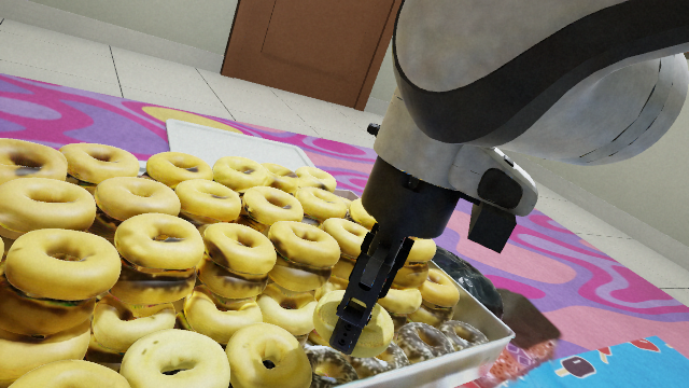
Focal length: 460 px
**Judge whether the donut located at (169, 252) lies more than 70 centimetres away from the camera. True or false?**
false

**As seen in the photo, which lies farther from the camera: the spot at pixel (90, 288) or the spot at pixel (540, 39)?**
the spot at pixel (90, 288)

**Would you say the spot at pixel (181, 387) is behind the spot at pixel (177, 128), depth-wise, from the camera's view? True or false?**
false

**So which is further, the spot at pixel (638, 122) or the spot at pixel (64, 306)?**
the spot at pixel (64, 306)

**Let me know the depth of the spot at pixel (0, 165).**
41.7 centimetres

